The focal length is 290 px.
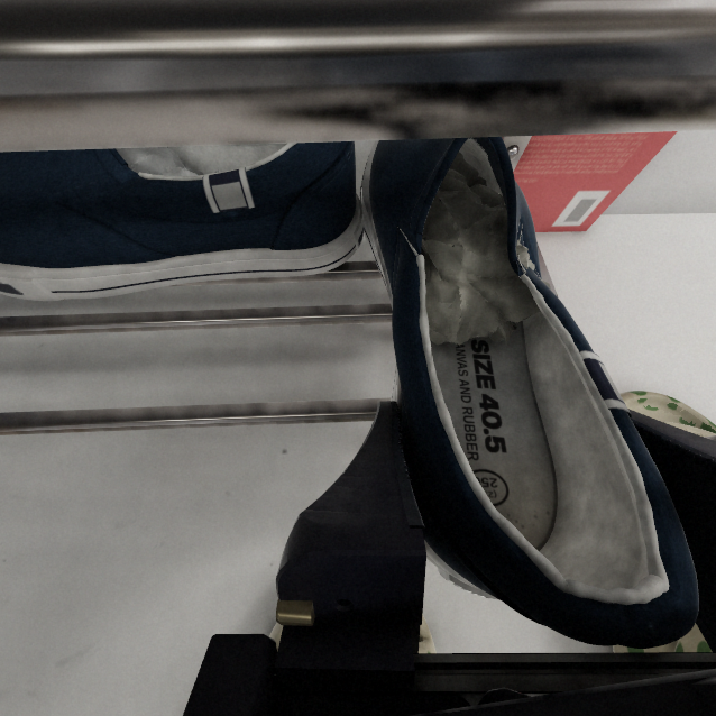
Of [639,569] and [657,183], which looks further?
[657,183]

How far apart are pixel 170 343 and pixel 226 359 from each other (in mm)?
53

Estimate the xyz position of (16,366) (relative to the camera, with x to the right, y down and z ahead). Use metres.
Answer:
(-0.288, 0.007, 0.236)

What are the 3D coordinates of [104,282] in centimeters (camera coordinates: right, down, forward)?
(-14.6, -4.4, 16.1)

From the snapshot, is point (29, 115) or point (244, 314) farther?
point (244, 314)

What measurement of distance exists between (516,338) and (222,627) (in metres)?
0.236

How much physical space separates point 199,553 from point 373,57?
0.815ft

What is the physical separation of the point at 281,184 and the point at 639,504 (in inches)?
6.29

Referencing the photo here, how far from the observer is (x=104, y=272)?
0.507ft

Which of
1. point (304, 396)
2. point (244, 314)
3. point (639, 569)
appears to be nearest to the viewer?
point (639, 569)

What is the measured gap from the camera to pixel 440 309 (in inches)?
4.82

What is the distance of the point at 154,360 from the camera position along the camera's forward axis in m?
0.239

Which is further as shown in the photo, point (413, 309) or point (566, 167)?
point (566, 167)

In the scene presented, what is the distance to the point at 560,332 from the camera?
9.2cm

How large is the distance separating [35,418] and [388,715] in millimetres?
201

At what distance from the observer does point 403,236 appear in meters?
0.116

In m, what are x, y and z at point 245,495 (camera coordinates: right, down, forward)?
(-0.080, 0.096, 0.202)

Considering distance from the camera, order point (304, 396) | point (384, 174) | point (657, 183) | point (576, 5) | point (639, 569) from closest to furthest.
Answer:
1. point (576, 5)
2. point (639, 569)
3. point (384, 174)
4. point (304, 396)
5. point (657, 183)

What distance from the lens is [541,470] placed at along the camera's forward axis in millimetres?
113

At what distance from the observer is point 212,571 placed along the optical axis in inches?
7.27

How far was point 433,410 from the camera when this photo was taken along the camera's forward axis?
79 mm

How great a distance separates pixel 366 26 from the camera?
21mm

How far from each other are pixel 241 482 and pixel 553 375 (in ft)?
0.661
